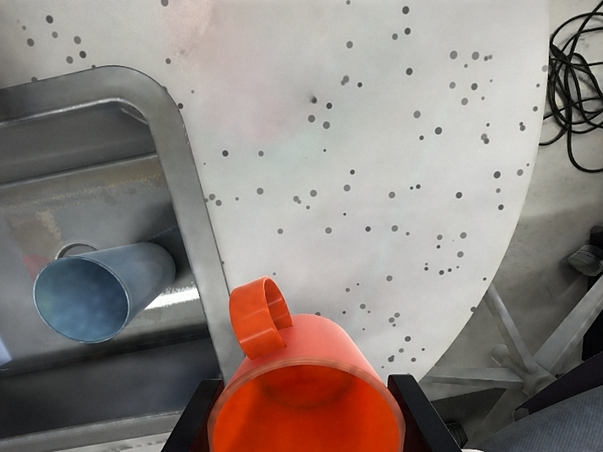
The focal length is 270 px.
Edge to edge, how wide is the blue-grey cup at (75, 289)? Report lengths in cm.
approx. 4.7 cm
Between the orange cup at (349, 437) and the blue-grey cup at (75, 289), how far is it? Report lengths in cm.
approx. 17.2 cm
nearer the camera? the blue-grey cup at (75, 289) or the orange cup at (349, 437)
the orange cup
